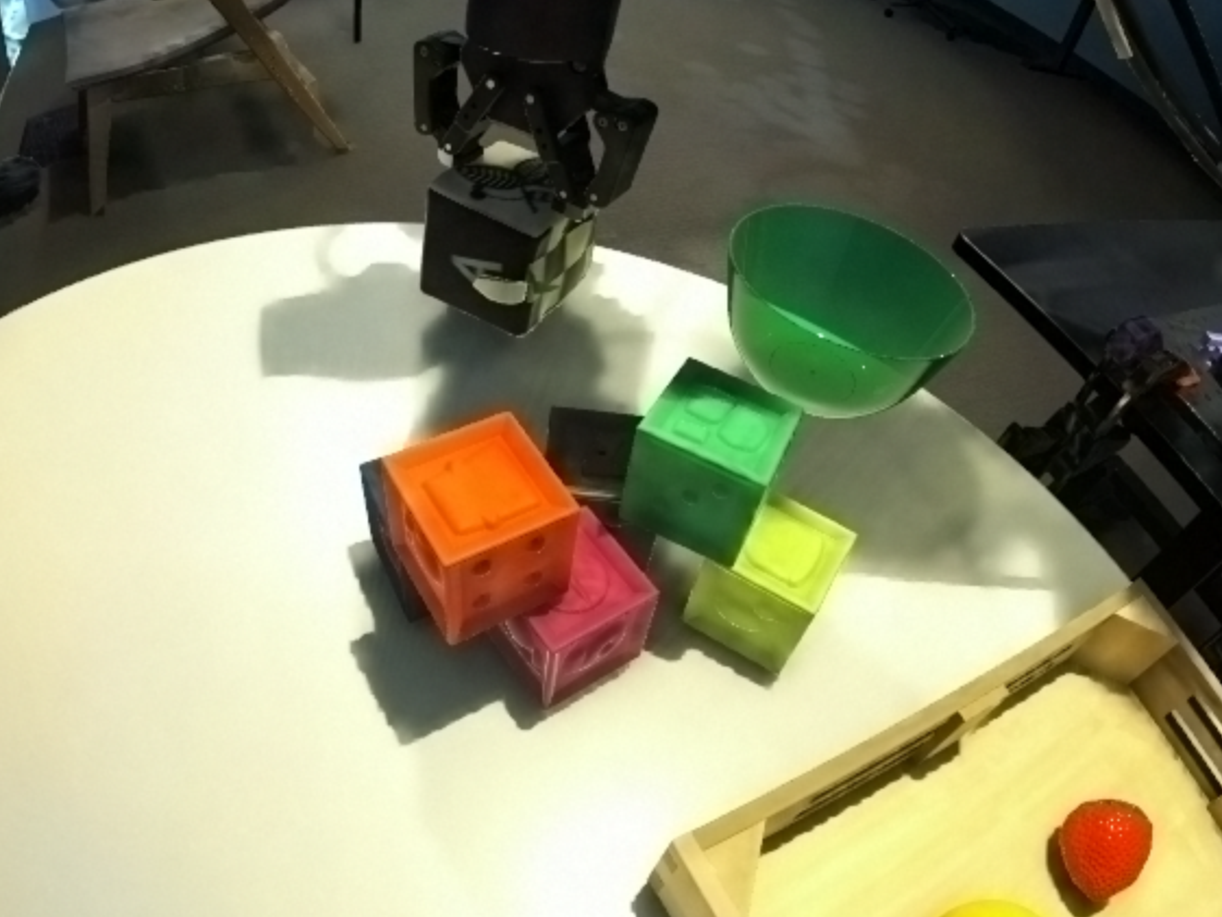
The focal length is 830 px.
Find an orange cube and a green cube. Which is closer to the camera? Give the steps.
Orange cube: at (497, 504), depth ~ 27.5 cm
Green cube: at (704, 451), depth ~ 30.9 cm
Comparison: 27.5 < 30.9
Closer to the camera: orange cube
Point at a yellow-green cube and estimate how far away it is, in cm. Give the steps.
Pixel: (735, 597)
Edges: (727, 646), (804, 507)
Apparent size = sqrt((804 - 727)**2 + (646 - 507)**2) = 159 px
Physical size ~ 7.5 cm
Depth = focal length * physical size / apparent size = 830 * 7.5 / 159 = 39.2 cm
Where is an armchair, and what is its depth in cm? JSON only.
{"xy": [157, 29], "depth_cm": 139.9}
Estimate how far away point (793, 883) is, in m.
0.325
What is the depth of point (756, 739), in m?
0.366
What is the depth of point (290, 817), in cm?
29.3
